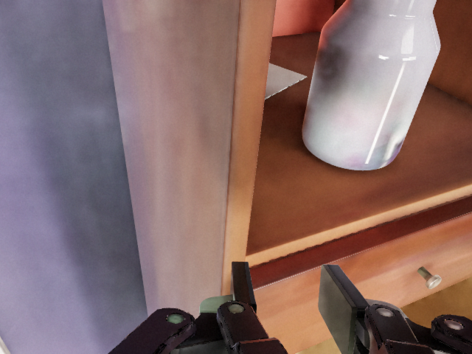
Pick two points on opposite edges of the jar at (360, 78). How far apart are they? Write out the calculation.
Actual span ≈ 8.3 cm
Endpoints: (314, 69), (423, 91)
Span in the image = √((423 - 314)² + (91 - 69)²) = 111 px
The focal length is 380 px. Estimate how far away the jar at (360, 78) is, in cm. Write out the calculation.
Distance from the camera = focal length · actual span / span in the image = 380 · 8.3 / 111 = 28.4 cm
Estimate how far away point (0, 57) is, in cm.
48.1
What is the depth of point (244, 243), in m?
0.233
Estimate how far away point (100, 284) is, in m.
0.804
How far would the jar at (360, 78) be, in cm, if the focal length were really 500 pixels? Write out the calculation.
Distance from the camera = focal length · actual span / span in the image = 500 · 8.3 / 111 = 37.4 cm
